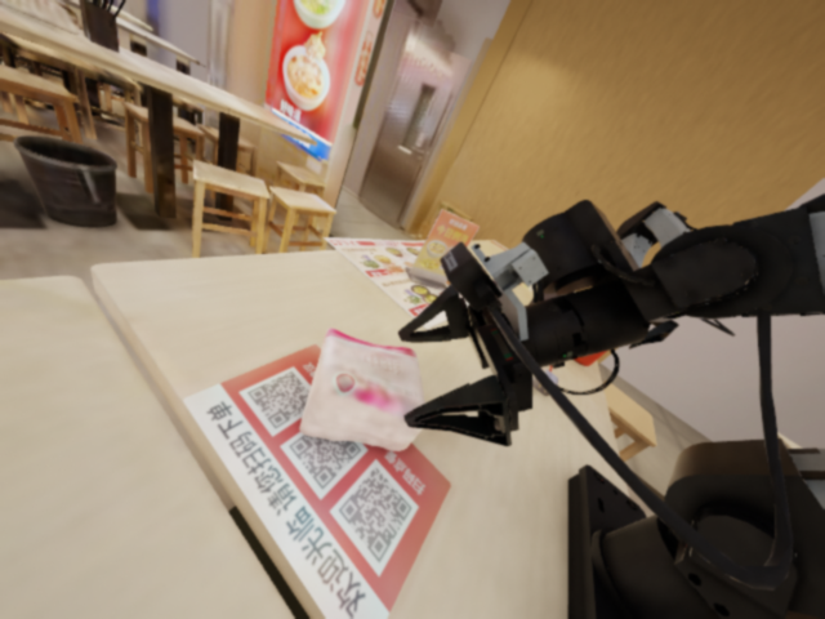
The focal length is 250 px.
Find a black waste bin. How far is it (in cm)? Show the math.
Pixel: (70, 176)
Edge pixels: (65, 140), (65, 224)
Span in the image = 224 − 140 = 84 px
True span ≈ 38.3 cm
Depth = focal length × true span / span in the image = 250 × 38.3 / 84 = 114.0 cm
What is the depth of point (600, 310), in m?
0.201
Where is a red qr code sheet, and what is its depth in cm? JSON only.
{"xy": [357, 544], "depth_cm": 17.0}
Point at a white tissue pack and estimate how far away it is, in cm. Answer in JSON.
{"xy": [357, 374], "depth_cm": 20.4}
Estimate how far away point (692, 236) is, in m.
0.159
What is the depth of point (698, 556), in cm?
14.4
